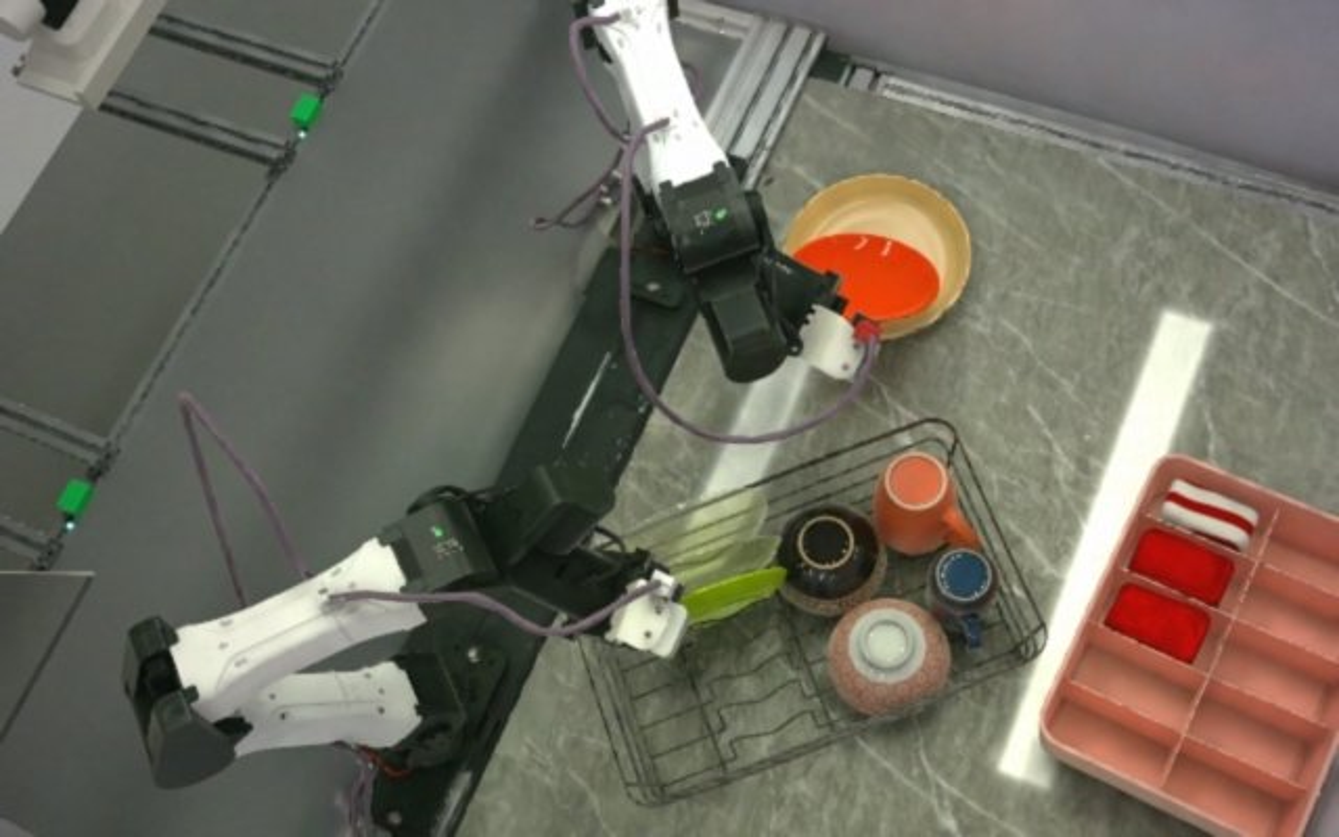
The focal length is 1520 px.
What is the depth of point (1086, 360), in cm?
157.2
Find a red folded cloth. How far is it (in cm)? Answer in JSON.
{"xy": [1172, 630], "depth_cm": 138.5}
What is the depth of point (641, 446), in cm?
160.9
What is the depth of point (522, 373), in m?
1.661
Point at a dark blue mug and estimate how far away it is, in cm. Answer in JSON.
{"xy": [959, 591], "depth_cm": 139.5}
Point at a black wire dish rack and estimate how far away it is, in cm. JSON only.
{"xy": [739, 775], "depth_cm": 137.8}
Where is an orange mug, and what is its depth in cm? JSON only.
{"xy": [913, 492], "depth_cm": 140.9}
